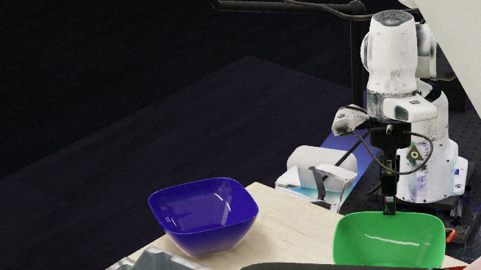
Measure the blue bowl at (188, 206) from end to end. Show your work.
Real span: about 20.1 cm
Edges: (161, 228), (256, 204)
Apparent span = sqrt((256 - 161)^2 + (228 - 204)^2) = 98 px
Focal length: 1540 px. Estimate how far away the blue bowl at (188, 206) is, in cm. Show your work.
Depth = focal length * real span / apparent span = 1540 * 20.1 / 98 = 315.9 cm
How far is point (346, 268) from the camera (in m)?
2.442
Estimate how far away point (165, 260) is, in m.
2.738
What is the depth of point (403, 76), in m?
2.668
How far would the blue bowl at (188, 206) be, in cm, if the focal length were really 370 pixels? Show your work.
Depth = focal length * real span / apparent span = 370 * 20.1 / 98 = 75.9 cm
